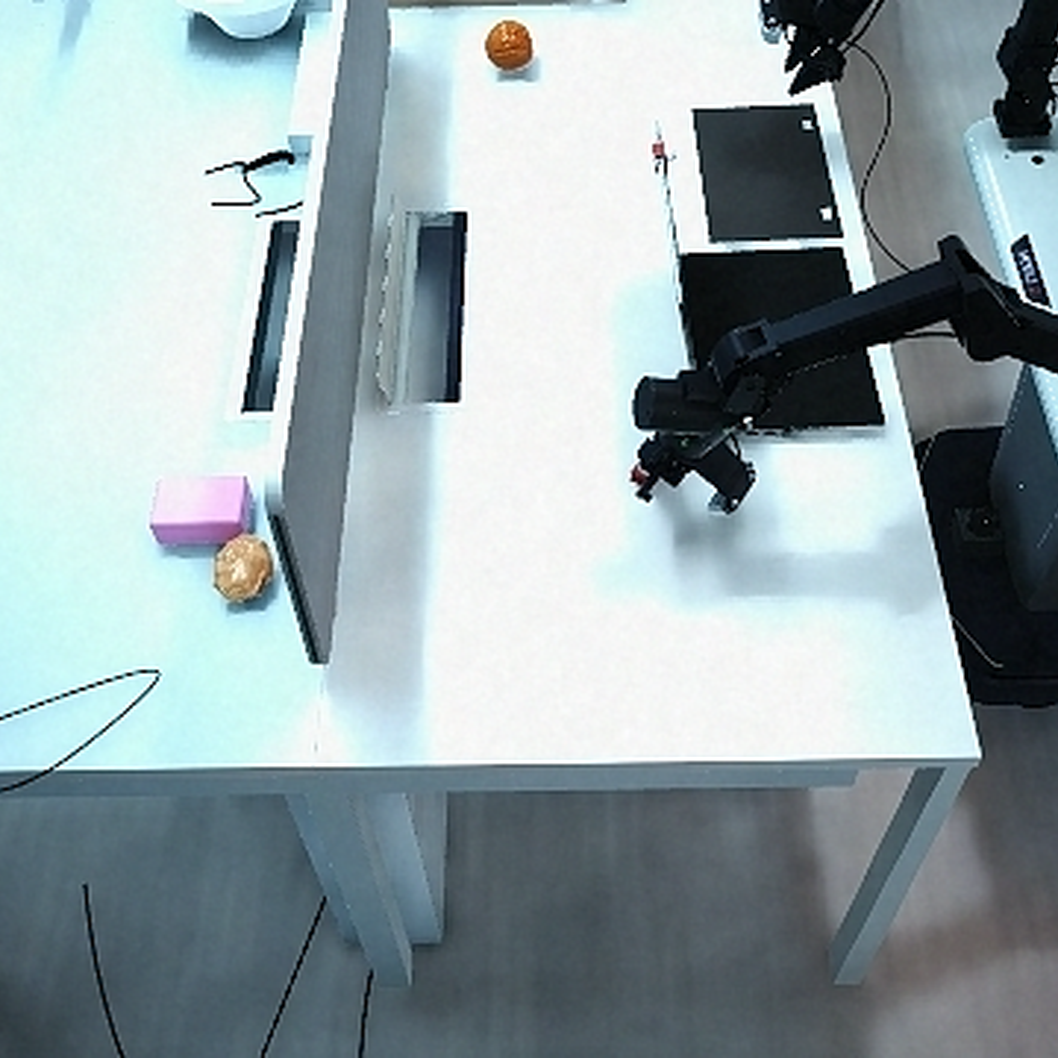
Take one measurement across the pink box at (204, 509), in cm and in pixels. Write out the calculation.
True span ≈ 11.5 cm
Endpoints: (152, 509), (249, 509)
Span in the image = 249 − 152 = 97 px
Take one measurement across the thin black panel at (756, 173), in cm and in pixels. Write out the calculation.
True span ≈ 18.8 cm
Endpoints: (699, 178), (828, 168)
Span in the image = √((828 − 699)² + (178 − 168)²) = 129 px
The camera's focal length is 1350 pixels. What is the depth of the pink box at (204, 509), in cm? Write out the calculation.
Distance from the camera = focal length × true span ÷ span in the image = 1350 × 11.5 ÷ 97 = 160.1 cm
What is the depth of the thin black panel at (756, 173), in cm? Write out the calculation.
Distance from the camera = focal length × true span ÷ span in the image = 1350 × 18.8 ÷ 129 = 196.7 cm
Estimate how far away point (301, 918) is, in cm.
211.4
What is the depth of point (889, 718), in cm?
143.9
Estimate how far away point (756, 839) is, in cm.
215.2
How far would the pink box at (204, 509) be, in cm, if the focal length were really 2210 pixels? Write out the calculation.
Distance from the camera = focal length × true span ÷ span in the image = 2210 × 11.5 ÷ 97 = 262.0 cm
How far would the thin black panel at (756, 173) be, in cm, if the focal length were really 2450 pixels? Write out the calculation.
Distance from the camera = focal length × true span ÷ span in the image = 2450 × 18.8 ÷ 129 = 357.1 cm
